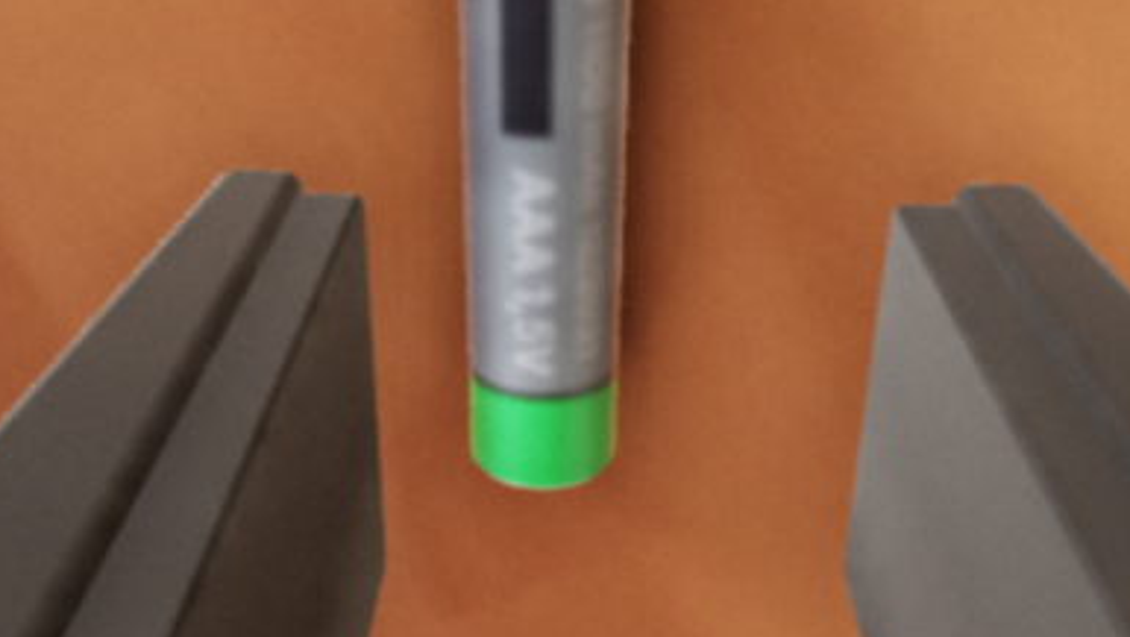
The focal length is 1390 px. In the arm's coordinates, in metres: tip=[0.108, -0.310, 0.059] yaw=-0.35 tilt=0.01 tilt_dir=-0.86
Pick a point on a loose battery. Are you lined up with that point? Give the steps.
Loose battery: at (535, 30)
Going straight down, the gripper lands at: (613, 254)
Error right in the picture ~ -0.005 m
Error up in the picture ~ 0.015 m
Picture right, in the arm's axes = (cos(yaw), sin(yaw)) = (cos(-0.35), sin(-0.35)) = (0.939, -0.343)
Picture up, in the arm's axes = (-sin(yaw), cos(yaw)) = (0.343, 0.939)
Move = error right * picture right + error up * picture up = -0.005 * (0.939, -0.343) + 0.015 * (0.343, 0.939) = (0.000, 0.016) m
Target = tip + move = (0.108, -0.310) + (0.000, 0.016) = (0.108, -0.294) m
Distance to move = sqrt(0.000**2 + 0.016**2) = 0.016 m
Lined up (within 0.02 m)? 0.016 < 0.02, so yes
